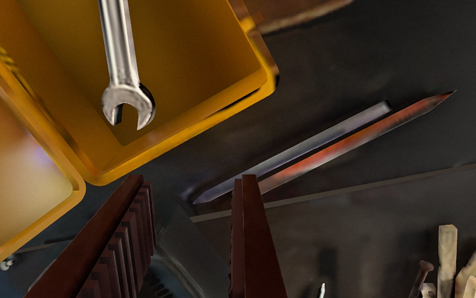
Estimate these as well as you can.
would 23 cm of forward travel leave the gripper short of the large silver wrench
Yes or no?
No.

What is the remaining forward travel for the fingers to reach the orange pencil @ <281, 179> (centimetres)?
9.3 cm.

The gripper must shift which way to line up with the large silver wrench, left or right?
Left.

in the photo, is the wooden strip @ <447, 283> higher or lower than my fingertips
Lower.

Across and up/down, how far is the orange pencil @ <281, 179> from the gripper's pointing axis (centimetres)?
3.8 cm right, 3.4 cm down.

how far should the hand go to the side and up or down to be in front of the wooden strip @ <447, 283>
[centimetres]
14.6 cm right, 10.3 cm down.

